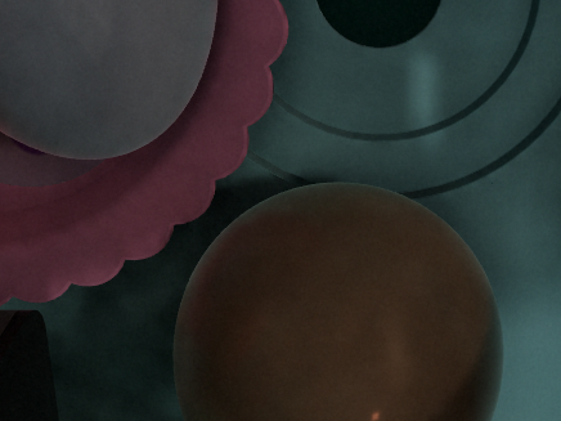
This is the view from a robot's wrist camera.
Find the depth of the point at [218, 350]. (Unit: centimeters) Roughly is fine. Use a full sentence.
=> The distance between the lens and the point at [218, 350] is 11 centimeters.
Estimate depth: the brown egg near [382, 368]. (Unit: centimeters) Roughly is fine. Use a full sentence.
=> In this image, the depth of the brown egg near [382, 368] is roughly 10 centimeters.
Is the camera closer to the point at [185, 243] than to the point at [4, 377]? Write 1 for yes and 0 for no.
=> 0
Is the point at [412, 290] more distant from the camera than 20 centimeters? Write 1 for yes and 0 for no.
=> 0
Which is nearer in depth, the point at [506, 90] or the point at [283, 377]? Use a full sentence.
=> Comparing how far the point at [506, 90] and the point at [283, 377] are from the camera, the nearer is the point at [283, 377].
